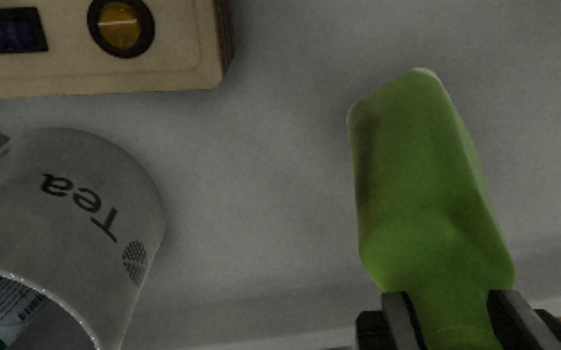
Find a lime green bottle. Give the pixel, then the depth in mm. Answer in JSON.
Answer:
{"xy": [434, 157], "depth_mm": 171}

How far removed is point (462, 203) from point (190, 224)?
168 mm

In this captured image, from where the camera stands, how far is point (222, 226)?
29.7 centimetres

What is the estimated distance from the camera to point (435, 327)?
0.456 feet

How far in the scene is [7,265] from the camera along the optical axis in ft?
0.644

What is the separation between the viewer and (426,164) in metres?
0.171

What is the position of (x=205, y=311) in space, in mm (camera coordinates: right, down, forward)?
(-38, 70, 314)

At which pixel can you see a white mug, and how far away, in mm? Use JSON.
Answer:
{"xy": [96, 217], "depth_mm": 237}

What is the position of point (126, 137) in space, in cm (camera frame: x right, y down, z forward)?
(-6.7, -1.6, 27.7)

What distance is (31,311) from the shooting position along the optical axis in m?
0.236

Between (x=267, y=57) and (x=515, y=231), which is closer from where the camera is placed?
(x=267, y=57)

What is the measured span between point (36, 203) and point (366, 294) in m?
0.157

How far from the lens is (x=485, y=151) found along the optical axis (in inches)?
10.62

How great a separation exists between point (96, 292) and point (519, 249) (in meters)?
0.193

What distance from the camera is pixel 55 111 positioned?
0.273 m

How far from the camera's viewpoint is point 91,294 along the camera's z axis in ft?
0.693

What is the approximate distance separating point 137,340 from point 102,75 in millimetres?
144

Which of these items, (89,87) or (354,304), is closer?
(89,87)

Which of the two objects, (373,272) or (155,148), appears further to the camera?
(155,148)
